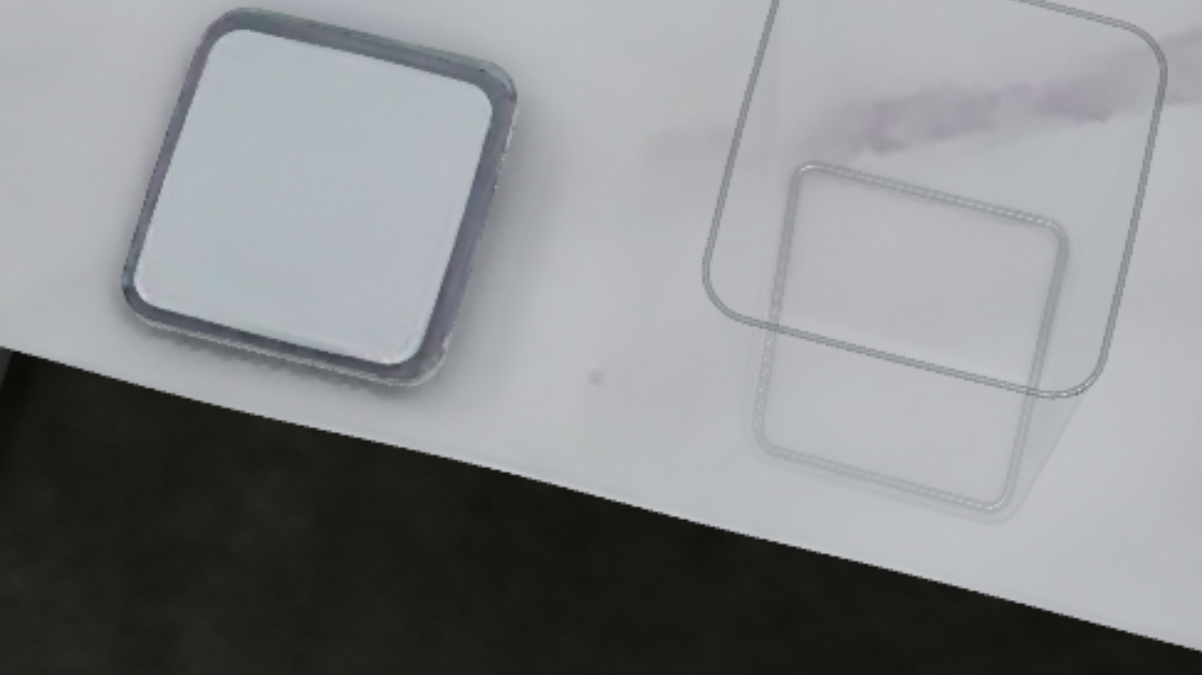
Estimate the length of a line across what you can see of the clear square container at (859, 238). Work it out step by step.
Real size ~ 12.1 cm
Edge pixels: (720, 189), (1122, 289)
Apparent size = sqrt((1122 - 720)**2 + (289 - 189)**2) = 414 px
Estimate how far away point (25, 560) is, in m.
1.707
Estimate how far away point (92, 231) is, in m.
1.012
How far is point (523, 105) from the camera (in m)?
1.019
